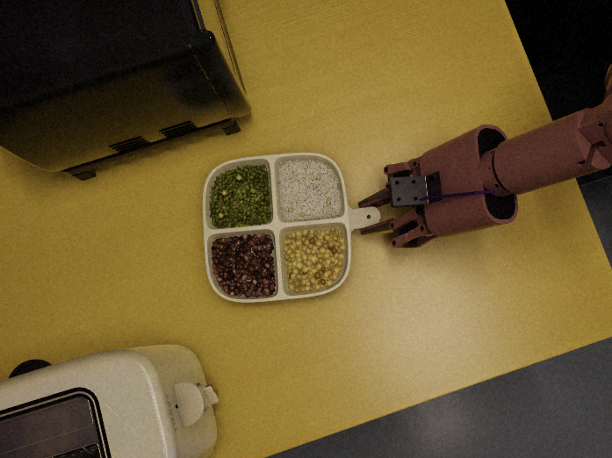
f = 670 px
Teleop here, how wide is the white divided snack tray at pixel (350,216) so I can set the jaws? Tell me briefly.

About 0.196m across.

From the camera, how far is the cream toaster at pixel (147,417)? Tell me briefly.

Around 0.568m.

